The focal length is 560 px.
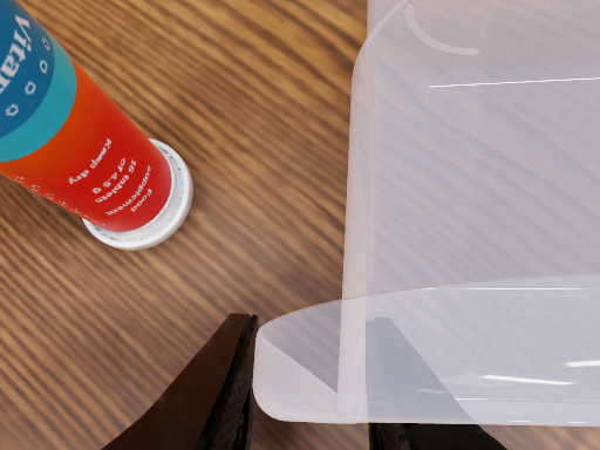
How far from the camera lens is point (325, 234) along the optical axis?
0.16 metres

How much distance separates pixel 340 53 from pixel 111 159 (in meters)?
0.09

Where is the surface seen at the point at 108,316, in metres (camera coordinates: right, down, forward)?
(-0.056, 0.027, 0.165)

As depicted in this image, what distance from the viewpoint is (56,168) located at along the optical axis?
11.4cm

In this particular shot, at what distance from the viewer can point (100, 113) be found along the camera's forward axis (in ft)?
0.39

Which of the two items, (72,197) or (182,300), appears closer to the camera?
(72,197)

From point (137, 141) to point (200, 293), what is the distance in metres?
0.05

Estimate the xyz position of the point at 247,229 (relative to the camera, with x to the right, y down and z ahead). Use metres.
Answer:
(-0.015, 0.001, 0.167)

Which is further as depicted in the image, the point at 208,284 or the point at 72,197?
the point at 208,284

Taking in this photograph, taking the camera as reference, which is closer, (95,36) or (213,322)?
(213,322)

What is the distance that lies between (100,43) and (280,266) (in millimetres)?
99

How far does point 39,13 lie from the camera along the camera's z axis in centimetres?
19.5

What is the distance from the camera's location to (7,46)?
8.8cm

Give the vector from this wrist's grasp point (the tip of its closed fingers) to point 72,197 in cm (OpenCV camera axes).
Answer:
(-5.4, -2.7, 3.0)

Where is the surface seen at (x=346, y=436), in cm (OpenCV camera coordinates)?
(1.2, 5.6, 14.9)

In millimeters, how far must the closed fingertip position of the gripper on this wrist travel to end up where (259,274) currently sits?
66

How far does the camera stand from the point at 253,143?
6.83 inches

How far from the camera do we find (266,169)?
0.17 m

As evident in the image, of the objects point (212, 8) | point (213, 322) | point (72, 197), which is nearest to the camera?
point (72, 197)

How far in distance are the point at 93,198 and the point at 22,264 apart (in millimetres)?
57

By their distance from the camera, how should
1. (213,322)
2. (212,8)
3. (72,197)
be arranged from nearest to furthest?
(72,197), (213,322), (212,8)

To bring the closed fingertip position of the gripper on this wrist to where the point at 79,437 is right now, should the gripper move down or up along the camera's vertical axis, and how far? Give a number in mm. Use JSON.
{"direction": "down", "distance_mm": 38}

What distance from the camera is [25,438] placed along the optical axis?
0.16m

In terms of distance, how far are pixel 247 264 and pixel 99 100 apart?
0.07 metres

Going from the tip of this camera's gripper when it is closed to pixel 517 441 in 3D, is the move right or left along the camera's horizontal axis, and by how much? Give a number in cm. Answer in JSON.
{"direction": "right", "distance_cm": 5.3}

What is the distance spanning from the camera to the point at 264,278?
162mm

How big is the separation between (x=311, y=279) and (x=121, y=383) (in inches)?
2.41
